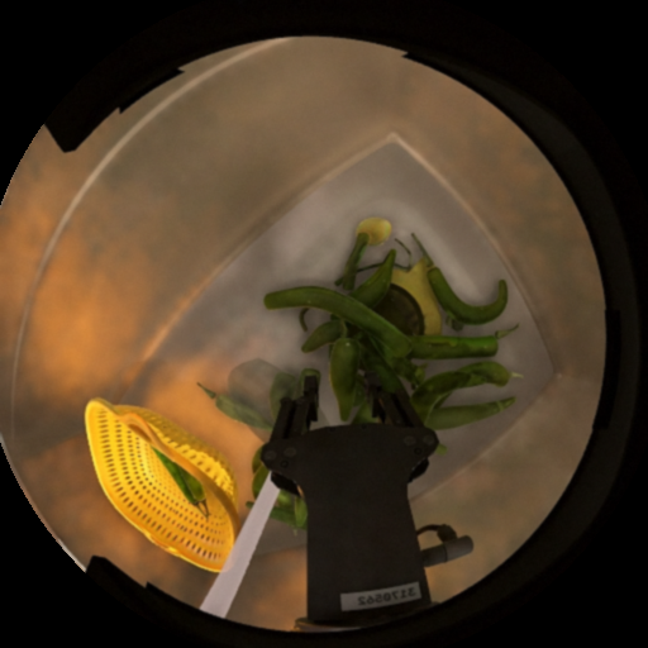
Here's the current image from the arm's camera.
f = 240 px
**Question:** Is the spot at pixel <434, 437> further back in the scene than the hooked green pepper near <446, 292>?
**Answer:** no

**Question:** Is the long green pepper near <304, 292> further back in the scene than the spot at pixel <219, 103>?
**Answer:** yes

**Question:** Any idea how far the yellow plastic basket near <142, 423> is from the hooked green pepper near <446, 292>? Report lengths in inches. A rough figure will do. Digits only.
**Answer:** 11

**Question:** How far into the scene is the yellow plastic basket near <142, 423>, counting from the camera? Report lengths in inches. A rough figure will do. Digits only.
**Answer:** 6

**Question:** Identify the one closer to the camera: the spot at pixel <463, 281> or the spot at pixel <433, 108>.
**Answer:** spot at pixel <433, 108>

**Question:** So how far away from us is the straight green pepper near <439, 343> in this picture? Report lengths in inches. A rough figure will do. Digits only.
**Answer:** 7

